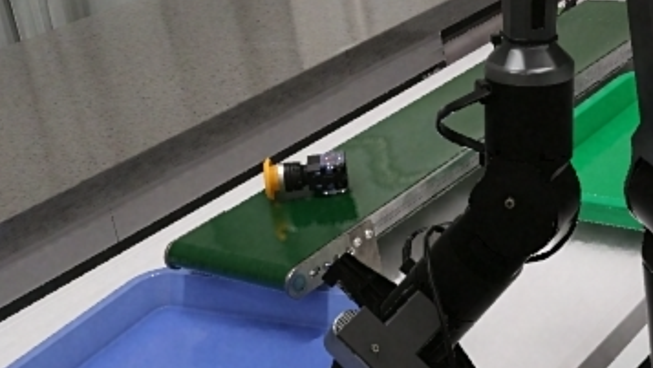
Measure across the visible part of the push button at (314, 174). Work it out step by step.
Real size ~ 7.5 cm
Opposite edges: (265, 179), (347, 171)
Size in pixels = sqrt((347 - 265)**2 + (179 - 171)**2) = 82 px
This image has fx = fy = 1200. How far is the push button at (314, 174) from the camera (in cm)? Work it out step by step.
Depth = focal length * real size / size in pixels = 1200 * 7.5 / 82 = 109.8 cm
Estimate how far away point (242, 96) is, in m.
1.35
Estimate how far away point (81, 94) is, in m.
1.45
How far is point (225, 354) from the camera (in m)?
0.99
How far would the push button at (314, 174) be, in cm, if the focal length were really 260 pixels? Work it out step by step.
Depth = focal length * real size / size in pixels = 260 * 7.5 / 82 = 23.8 cm
